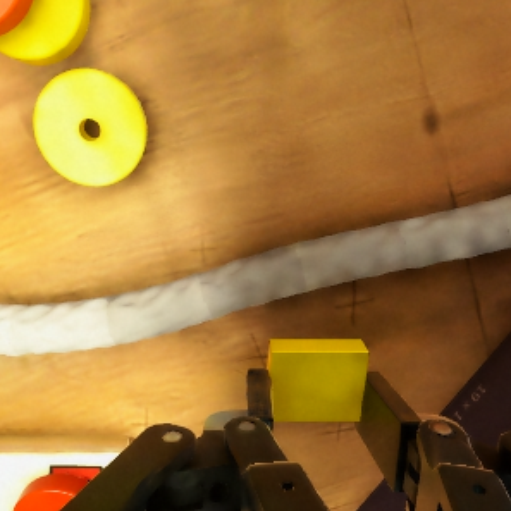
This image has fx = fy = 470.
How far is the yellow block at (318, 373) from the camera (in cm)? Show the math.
Physical span ≈ 2.8 cm
Opposite edges: (318, 338), (318, 421)
Apparent span = 421 - 338 = 83 px
Distance from the camera = focal length × physical span / apparent span = 470 × 2.8 / 83 = 15.9 cm
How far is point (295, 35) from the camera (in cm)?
15.4
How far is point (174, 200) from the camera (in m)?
0.171
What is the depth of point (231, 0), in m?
0.150
